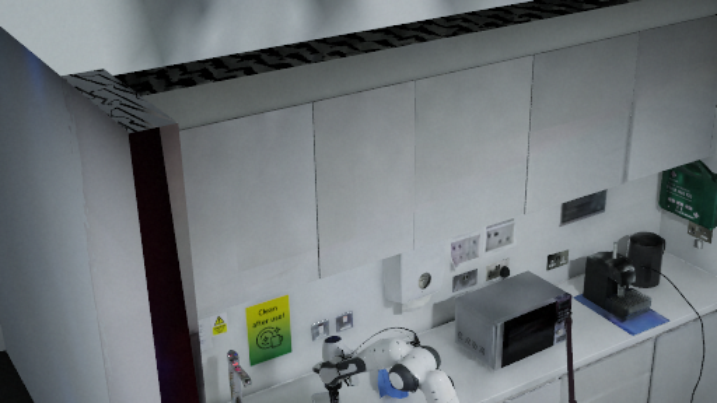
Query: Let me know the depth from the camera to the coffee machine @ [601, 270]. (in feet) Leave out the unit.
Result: 15.6
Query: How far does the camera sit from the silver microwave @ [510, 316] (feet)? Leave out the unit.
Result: 14.0
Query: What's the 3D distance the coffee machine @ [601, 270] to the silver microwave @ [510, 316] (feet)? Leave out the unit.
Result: 2.4
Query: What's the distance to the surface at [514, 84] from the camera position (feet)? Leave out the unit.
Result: 13.2
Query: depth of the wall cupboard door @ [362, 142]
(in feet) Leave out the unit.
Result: 12.2
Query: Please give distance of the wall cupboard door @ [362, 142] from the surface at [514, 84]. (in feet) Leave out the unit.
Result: 2.4
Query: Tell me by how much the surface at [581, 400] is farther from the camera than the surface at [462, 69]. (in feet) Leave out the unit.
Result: 2.2
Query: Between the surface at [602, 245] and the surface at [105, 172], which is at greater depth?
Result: surface at [602, 245]
